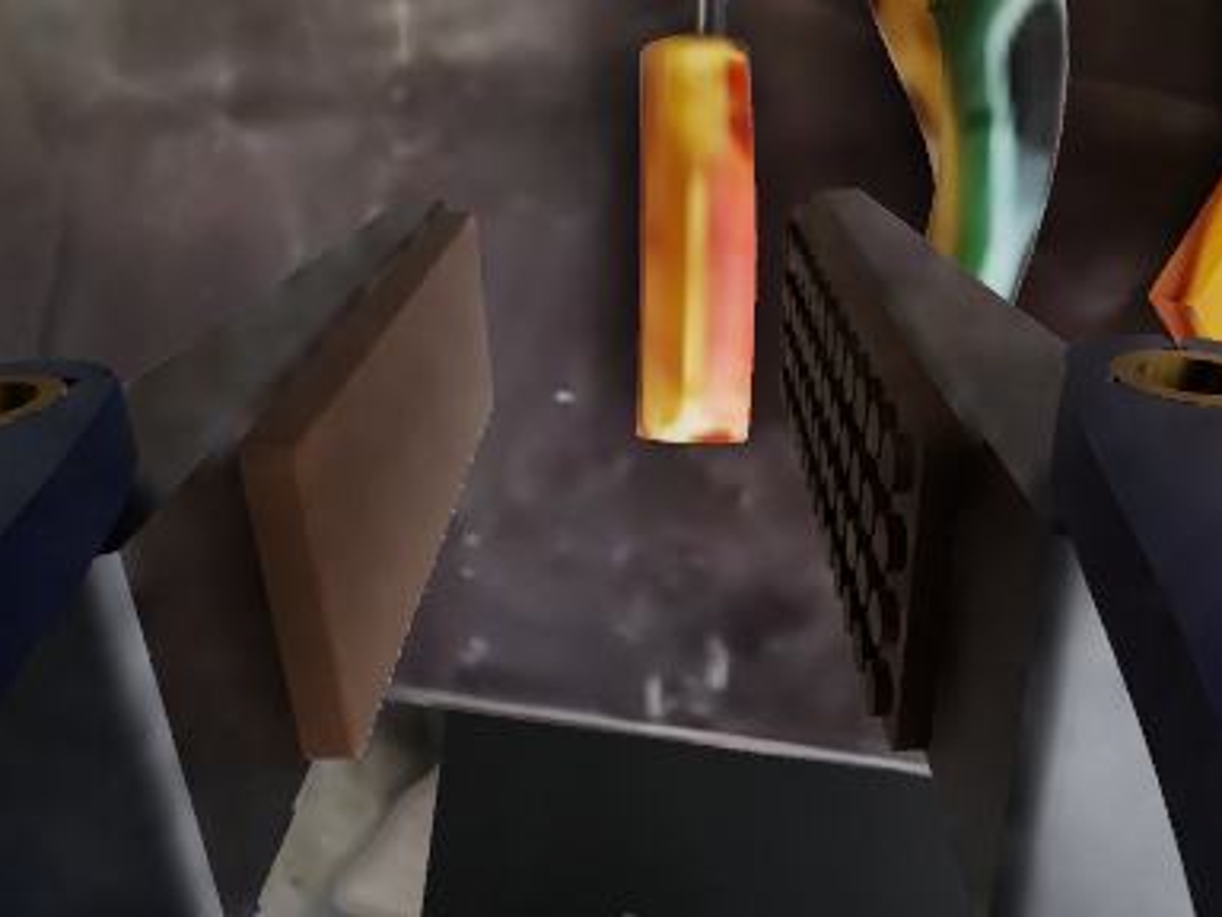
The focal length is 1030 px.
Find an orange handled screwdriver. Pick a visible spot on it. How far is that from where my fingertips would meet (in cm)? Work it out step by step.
Where the fingertips would meet: pixel (632, 311), depth ≈ 10.1 cm
Orange handled screwdriver: pixel (673, 113), depth ≈ 17.1 cm
Ahead = object depth − fingertip depth = 17.1 − 10.1 = 7.0 cm
Right of the fingertips ≈ 0.5 cm
Down from the fingertips ≈ -4.3 cm
Straight-line distance = √(ahead² + right² + down²) = √(7.0² + 0.5² + (-4.3)²) = 8.2 cm
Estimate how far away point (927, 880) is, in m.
0.59
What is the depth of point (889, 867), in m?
0.59
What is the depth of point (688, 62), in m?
0.17
